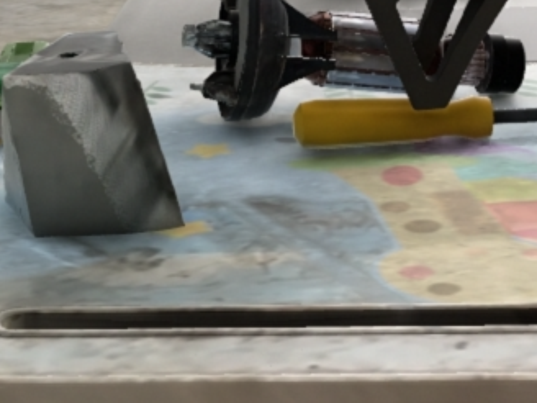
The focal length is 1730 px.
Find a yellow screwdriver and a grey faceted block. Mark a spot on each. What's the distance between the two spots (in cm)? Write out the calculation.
Yellow screwdriver: pixel (311, 130), depth ≈ 72.9 cm
Grey faceted block: pixel (79, 113), depth ≈ 64.7 cm
Offset in the image plane ≈ 8.9 cm
Depth offset = 72.9 - 64.7 = 8.2 cm
Total distance = √(offset in the image plane² + depth offset²) = √(8.9² + 8.2²) = 12.1 cm
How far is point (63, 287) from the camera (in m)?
0.601
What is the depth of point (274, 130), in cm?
77.4
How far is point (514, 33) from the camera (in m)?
1.091
